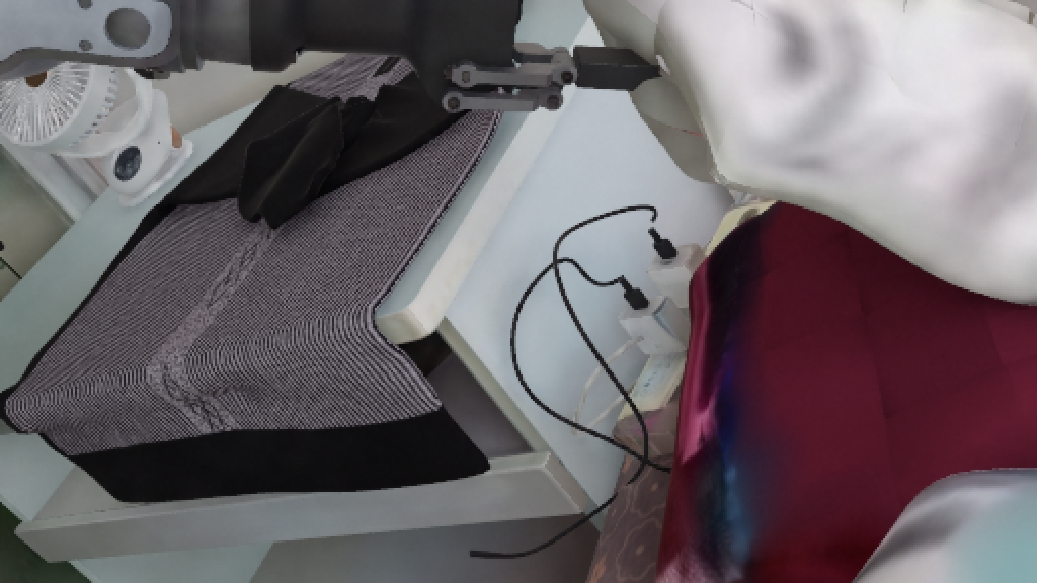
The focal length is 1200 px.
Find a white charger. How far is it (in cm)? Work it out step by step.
Location: (669, 328)
Edge pixels: (621, 277), (677, 351)
Size in pixels = sqrt((677 - 621)**2 + (351 - 277)**2) = 93 px
True size ~ 6.8 cm
Depth = focal length * true size / size in pixels = 1200 * 6.8 / 93 = 87.7 cm
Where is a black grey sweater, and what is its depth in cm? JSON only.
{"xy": [173, 361], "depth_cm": 88.7}
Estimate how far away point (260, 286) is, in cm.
90.1
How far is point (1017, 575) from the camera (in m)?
0.348
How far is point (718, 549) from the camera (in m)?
0.587
